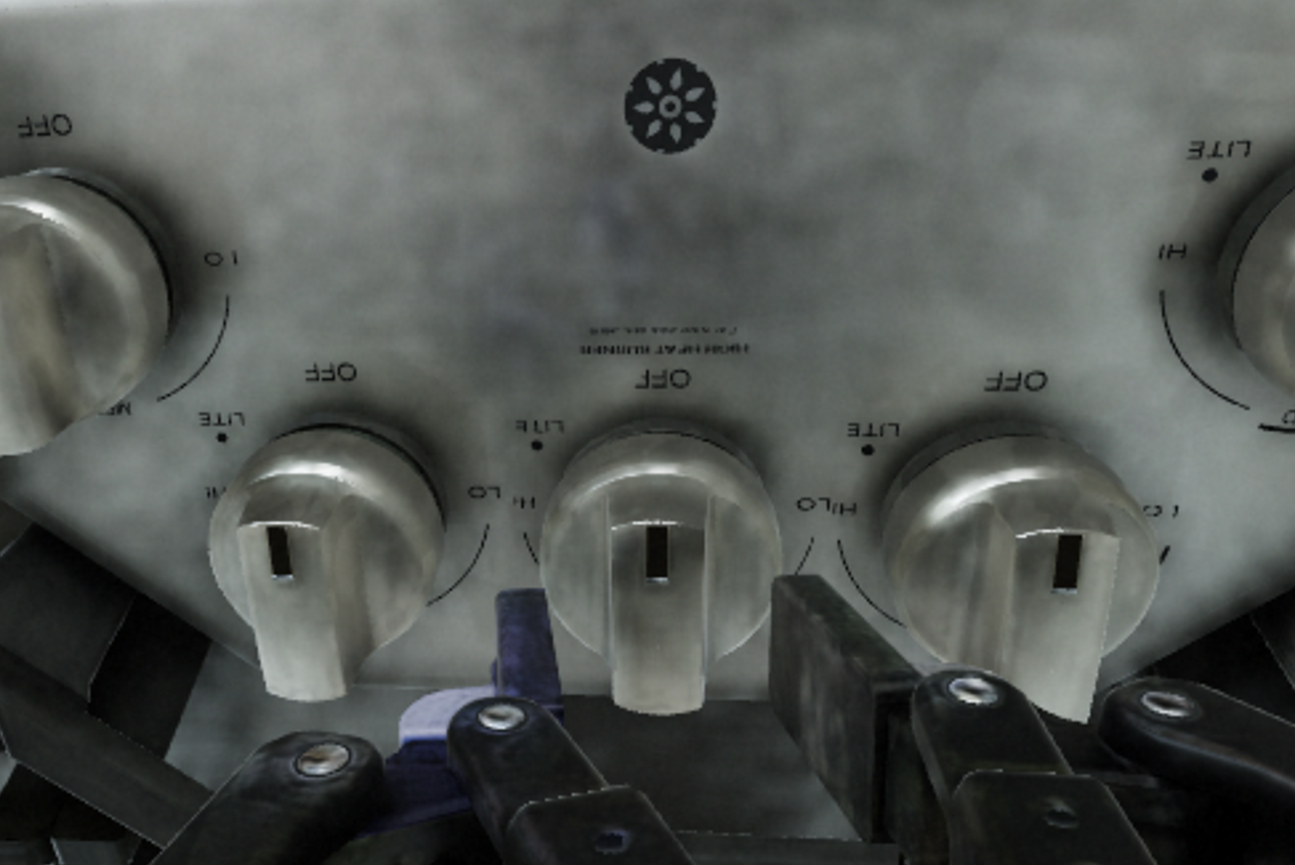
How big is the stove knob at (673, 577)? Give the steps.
True size ≈ 4.3 cm
Endpoints: (553, 490), (751, 635)
Size in the image = √((751 - 553)² + (635 - 490)²) = 245 px
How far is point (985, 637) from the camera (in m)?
0.188
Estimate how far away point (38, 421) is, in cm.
18.5
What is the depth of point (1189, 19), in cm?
17.3
